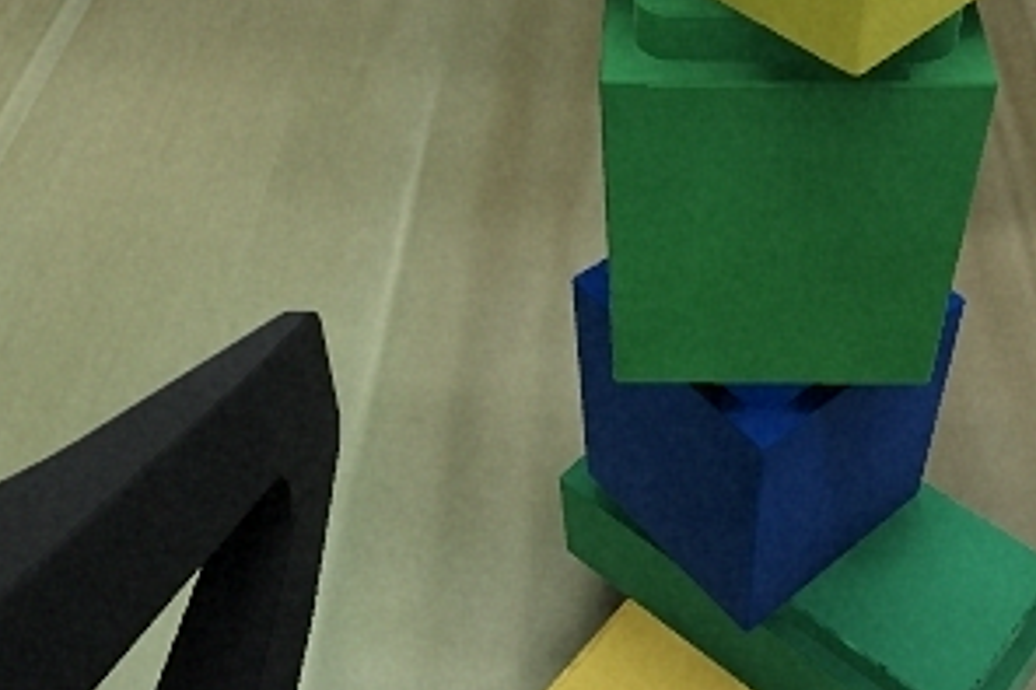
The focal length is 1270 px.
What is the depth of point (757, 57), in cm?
10.2
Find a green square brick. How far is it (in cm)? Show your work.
Location: (855, 229)
Edges: (602, 160), (975, 186)
Size in pixels = √((975 − 602)² + (186 − 160)²) = 374 px
Physical size ≈ 3.2 cm
Depth = focal length × physical size ÷ size in pixels = 1270 × 3.2 ÷ 374 = 10.9 cm
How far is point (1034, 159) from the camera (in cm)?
27.5
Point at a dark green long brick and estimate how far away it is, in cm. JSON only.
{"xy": [925, 653], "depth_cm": 15.4}
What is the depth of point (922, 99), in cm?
10.2
